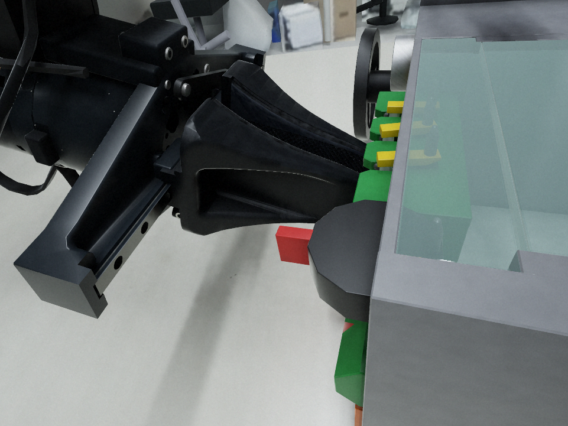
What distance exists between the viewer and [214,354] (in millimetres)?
184

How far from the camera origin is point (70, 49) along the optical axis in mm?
119

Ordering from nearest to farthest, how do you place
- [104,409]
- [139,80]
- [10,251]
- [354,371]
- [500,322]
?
[500,322], [354,371], [139,80], [104,409], [10,251]

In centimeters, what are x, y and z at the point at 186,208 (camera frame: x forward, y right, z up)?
(13.4, -3.8, 0.2)

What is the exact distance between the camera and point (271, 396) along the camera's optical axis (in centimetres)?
16.4

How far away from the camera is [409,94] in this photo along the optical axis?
0.103m

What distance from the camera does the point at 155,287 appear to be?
22.2cm

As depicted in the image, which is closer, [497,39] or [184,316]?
[497,39]

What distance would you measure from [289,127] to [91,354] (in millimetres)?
166

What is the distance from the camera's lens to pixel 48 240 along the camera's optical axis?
96 mm

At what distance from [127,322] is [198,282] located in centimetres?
4.6

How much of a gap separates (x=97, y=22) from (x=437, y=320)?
15.5 cm

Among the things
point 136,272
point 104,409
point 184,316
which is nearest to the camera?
point 104,409

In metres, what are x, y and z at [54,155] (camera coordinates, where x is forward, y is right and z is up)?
(0.139, -0.092, 0.023)

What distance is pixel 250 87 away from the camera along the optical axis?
14.2cm

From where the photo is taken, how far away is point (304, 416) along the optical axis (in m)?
0.156

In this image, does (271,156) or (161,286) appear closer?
(271,156)

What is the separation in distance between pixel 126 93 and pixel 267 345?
0.136 metres

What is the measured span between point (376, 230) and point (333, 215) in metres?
0.012

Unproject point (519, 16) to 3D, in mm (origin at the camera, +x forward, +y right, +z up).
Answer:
(140, 96, 80)

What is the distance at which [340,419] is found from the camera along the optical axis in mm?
153

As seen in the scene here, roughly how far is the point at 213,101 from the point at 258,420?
13.9 centimetres

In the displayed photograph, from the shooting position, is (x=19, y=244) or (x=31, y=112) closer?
(x=31, y=112)
